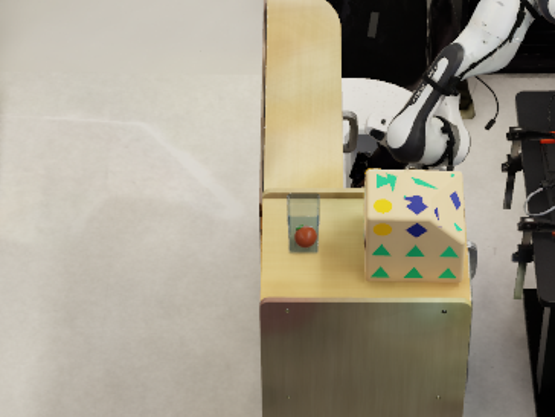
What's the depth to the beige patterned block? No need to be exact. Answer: approx. 13 feet
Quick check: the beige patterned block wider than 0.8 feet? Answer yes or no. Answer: no
